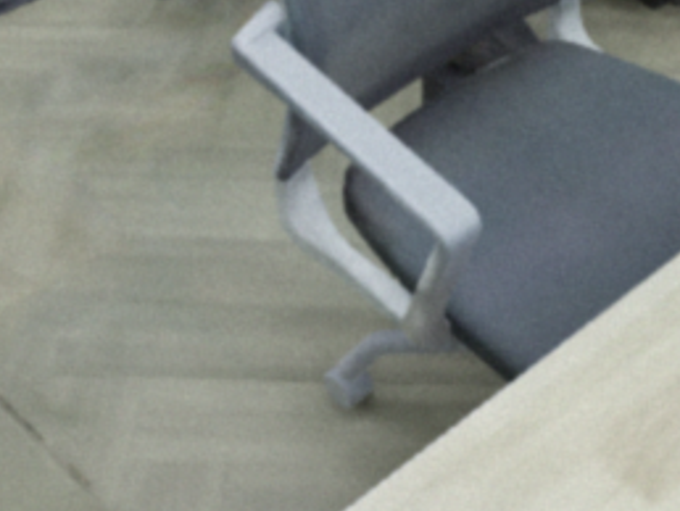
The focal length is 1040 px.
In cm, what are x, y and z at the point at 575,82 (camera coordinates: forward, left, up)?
(123.4, -28.1, 20.5)

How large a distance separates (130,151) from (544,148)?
3.070ft

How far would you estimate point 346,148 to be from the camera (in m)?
0.869

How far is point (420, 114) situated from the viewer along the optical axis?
120.8 centimetres

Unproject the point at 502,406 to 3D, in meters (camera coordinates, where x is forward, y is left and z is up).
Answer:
(0.644, -0.102, -0.095)

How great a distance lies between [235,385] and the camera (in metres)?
1.520

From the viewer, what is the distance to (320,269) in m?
1.667

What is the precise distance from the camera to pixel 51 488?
1.406 metres

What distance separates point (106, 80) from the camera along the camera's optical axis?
2.021 m

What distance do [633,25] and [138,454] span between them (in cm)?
130.3

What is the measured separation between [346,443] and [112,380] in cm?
36.2

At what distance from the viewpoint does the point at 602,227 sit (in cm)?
107.3

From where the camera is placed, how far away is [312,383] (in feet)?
4.974

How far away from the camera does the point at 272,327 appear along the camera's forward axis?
1591mm

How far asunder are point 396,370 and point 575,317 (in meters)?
0.563

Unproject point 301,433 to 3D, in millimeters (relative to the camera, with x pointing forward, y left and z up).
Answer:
(1458, 53, -250)
